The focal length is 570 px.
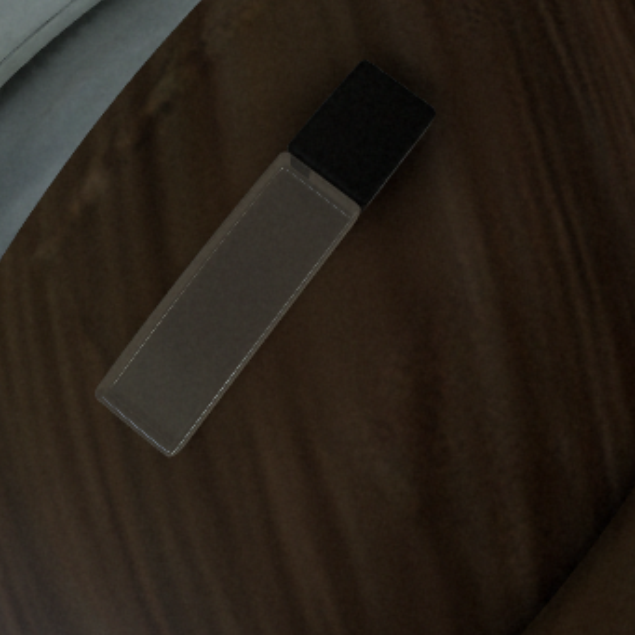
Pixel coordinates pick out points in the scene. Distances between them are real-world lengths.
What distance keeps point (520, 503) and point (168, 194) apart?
7.5cm

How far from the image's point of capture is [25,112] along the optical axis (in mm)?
410

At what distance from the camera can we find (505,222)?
0.292 feet

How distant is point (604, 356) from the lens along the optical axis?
0.292ft

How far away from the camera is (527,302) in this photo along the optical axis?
89 millimetres

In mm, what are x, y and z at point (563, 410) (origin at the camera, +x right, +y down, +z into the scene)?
(40, 16, 88)

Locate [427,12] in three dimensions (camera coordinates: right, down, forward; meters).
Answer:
(0.019, -0.054, 0.091)

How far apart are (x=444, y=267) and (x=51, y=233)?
6.3 centimetres

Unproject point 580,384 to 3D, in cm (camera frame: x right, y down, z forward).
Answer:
(4.4, 1.2, 8.8)

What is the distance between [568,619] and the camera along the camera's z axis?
0.076 meters

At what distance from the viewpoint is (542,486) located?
0.286 feet

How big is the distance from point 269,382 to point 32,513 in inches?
1.80

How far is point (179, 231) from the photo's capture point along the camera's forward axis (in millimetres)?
86

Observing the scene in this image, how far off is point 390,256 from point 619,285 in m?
0.041

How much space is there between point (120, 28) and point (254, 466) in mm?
458

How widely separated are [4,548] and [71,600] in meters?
0.014

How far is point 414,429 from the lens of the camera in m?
0.087

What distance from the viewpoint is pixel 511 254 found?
8.9 centimetres
